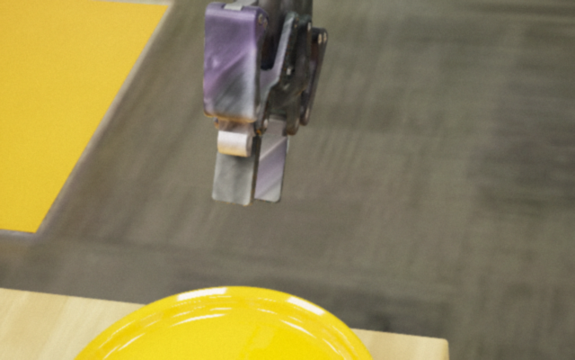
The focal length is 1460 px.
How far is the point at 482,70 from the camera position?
2.238 metres

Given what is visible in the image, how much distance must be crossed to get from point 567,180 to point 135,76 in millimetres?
714

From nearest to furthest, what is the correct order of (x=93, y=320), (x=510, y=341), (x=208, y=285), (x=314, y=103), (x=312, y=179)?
(x=93, y=320), (x=510, y=341), (x=208, y=285), (x=312, y=179), (x=314, y=103)

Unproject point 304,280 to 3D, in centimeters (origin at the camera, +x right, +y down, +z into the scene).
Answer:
(2.2, 13.2, 192.1)

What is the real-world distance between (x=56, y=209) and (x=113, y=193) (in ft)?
0.278

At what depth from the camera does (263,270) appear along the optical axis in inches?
76.53

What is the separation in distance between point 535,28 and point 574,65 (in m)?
0.117

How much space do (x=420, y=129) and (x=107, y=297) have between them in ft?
1.749

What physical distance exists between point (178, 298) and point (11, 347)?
120 mm

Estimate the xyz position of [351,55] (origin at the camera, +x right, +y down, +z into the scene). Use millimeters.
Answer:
(101, -196, 2303)

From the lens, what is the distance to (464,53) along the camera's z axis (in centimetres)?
227.6

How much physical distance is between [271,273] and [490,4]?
0.691m

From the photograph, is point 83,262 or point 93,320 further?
point 83,262

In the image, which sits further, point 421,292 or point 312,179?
point 312,179

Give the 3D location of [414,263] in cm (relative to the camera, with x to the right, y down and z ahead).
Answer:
(16.7, 10.9, 192.5)

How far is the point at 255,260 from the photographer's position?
77.18 inches

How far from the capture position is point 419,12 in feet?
7.801

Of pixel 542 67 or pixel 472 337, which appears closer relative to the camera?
pixel 472 337

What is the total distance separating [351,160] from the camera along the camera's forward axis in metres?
2.102

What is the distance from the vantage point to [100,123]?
87.86 inches

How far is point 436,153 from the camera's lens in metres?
2.095

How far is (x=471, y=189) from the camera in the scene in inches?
79.82

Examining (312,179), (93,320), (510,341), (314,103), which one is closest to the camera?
(93,320)
